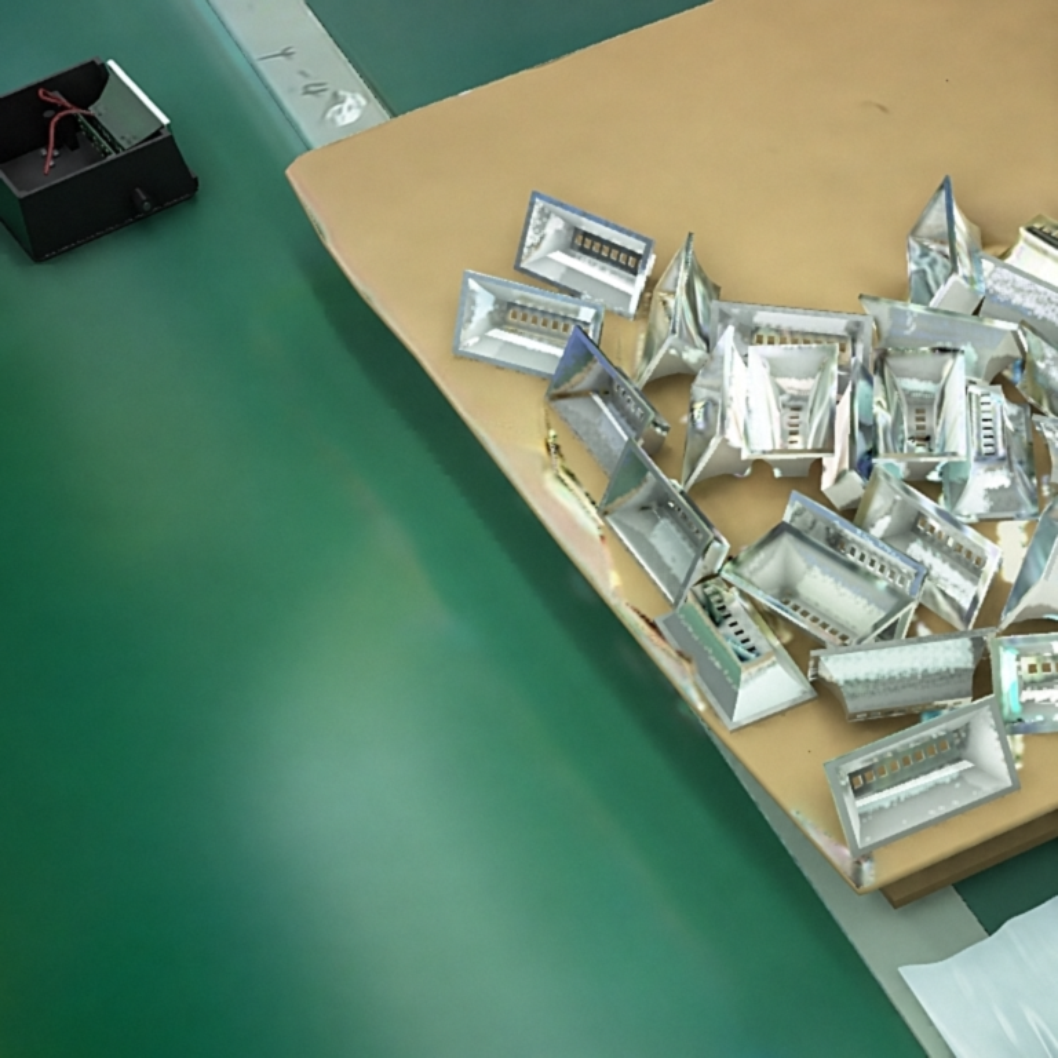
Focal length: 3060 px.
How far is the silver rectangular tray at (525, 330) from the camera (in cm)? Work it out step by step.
Real size ≈ 3.4 cm
Edges: (515, 370), (536, 287)
Apparent size = sqrt((536 - 515)^2 + (370 - 287)^2) = 86 px
Depth = focal length * real size / apparent size = 3060 * 3.4 / 86 = 121.0 cm
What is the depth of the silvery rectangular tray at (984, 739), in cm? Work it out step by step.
Real size ≈ 6.3 cm
Edges: (837, 811), (1008, 741)
Apparent size = sqrt((1008 - 837)^2 + (811 - 741)^2) = 185 px
Depth = focal length * real size / apparent size = 3060 * 6.3 / 185 = 104.2 cm
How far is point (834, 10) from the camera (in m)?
1.369
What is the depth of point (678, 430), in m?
1.170
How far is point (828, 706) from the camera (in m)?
1.055
